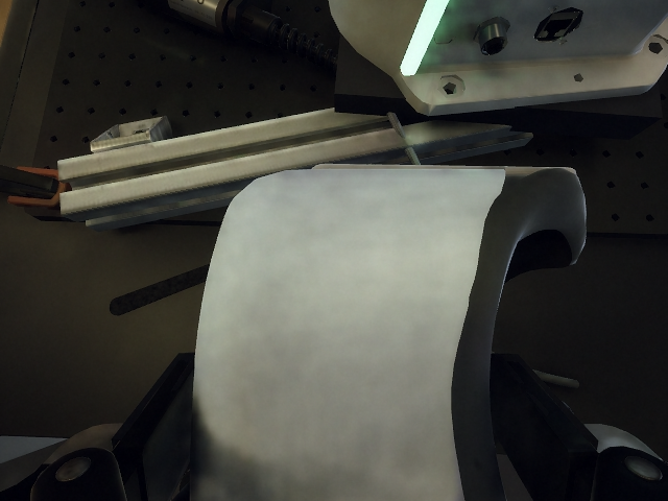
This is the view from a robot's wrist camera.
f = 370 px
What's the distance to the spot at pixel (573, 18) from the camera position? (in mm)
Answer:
197
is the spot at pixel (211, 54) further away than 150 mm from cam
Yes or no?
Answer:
Yes
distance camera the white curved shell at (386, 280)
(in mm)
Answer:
93
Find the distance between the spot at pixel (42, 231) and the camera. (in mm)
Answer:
288
